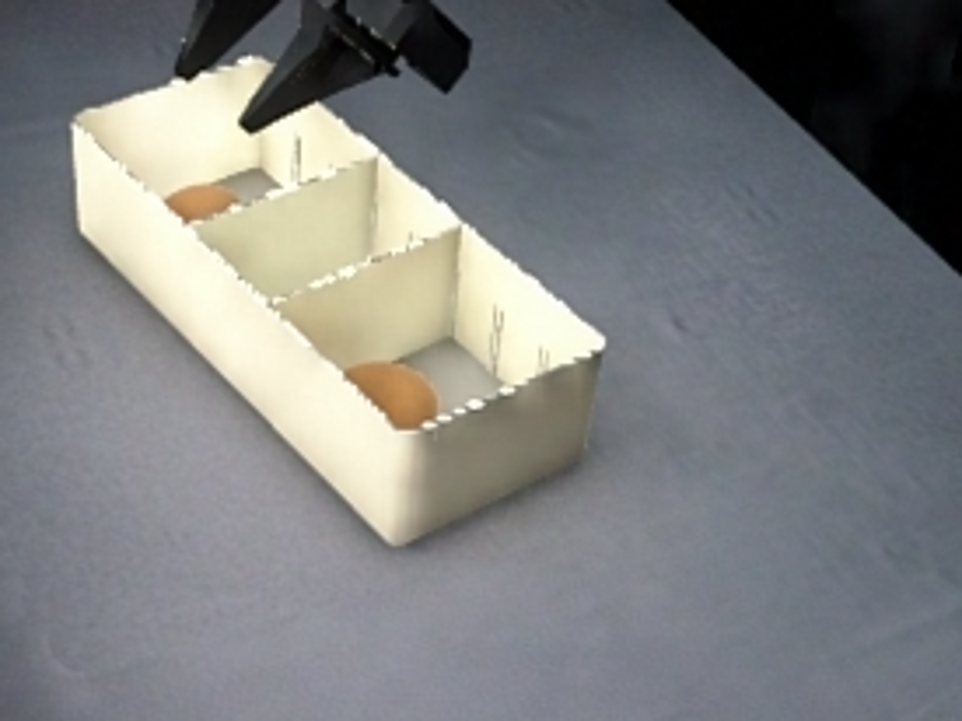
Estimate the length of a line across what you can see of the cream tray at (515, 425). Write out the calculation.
Actual span ≈ 13.5 cm
Edge pixels: (231, 382), (424, 189)
Span in the image = √((424 − 231)² + (382 − 189)²) = 273 px
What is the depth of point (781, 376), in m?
1.012
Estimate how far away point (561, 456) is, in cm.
93.5
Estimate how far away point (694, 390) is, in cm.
99.7
